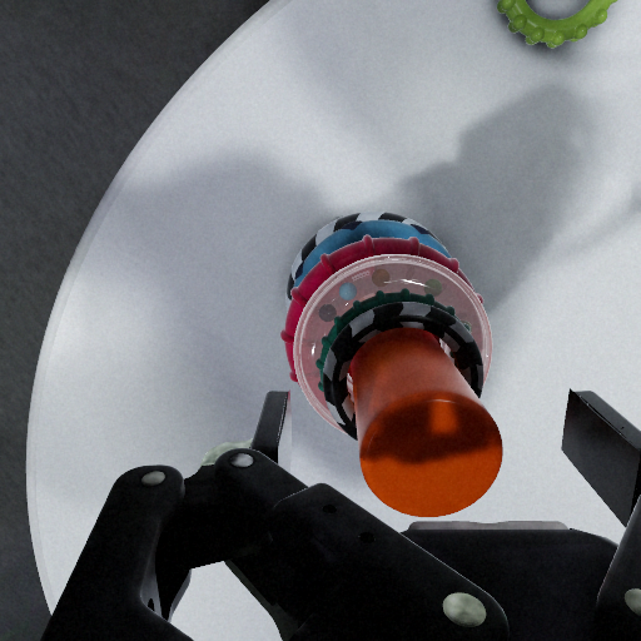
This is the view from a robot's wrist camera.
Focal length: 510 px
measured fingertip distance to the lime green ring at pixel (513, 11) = 22 centimeters
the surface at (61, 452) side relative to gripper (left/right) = left
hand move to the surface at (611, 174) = 14 centimeters to the right, then 7 centimeters up, then 16 centimeters forward
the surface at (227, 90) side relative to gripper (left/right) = left
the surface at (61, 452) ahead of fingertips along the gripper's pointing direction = 16 centimeters
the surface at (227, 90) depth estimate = 29 centimeters
